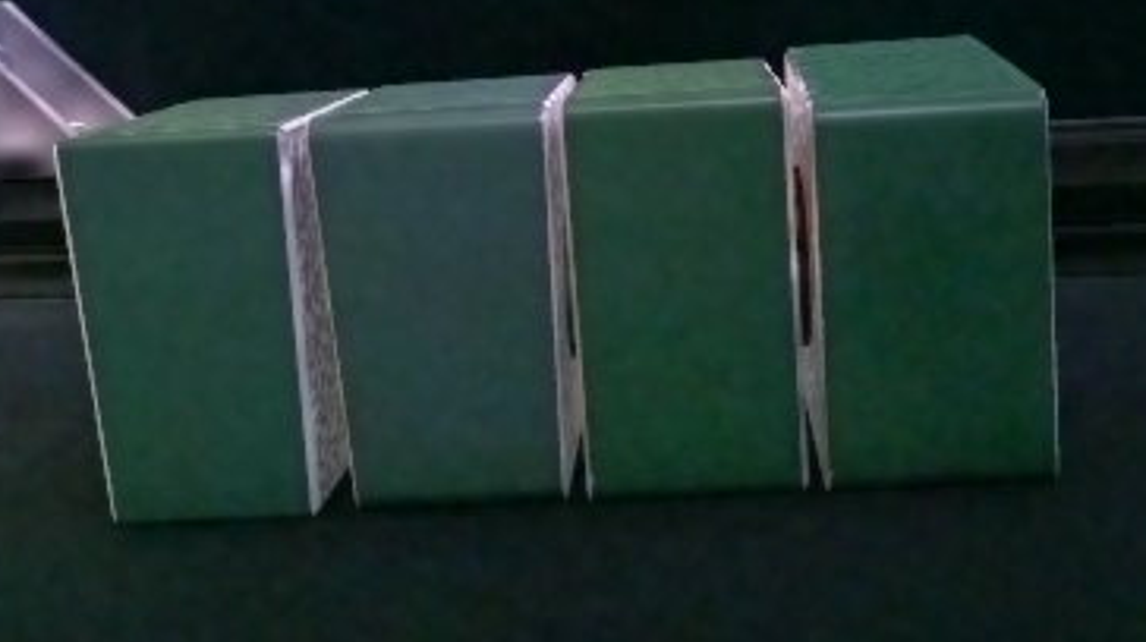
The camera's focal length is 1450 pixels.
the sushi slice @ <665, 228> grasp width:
2.1 centimeters
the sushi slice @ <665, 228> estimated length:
4.2 centimeters
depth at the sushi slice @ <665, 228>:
12.9 centimeters
